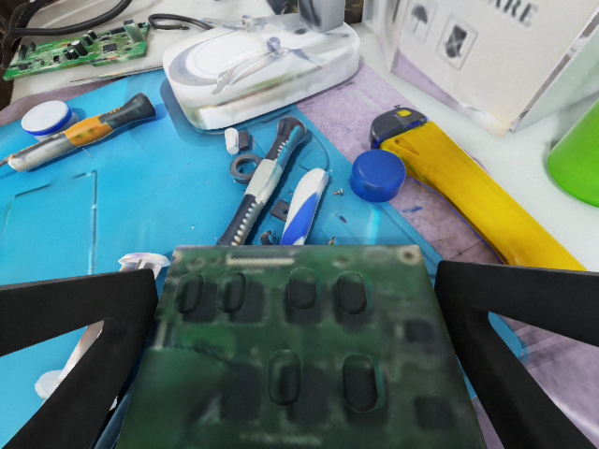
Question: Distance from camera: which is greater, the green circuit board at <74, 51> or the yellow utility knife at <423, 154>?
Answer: the green circuit board

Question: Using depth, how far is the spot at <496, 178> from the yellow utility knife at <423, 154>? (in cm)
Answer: about 5 centimetres

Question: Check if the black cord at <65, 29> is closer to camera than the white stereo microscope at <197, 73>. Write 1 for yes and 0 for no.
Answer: 0

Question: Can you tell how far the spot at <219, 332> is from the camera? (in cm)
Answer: about 7 centimetres

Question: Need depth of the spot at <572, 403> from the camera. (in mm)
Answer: about 105 millimetres

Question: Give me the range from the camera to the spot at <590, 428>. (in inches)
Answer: about 4 inches

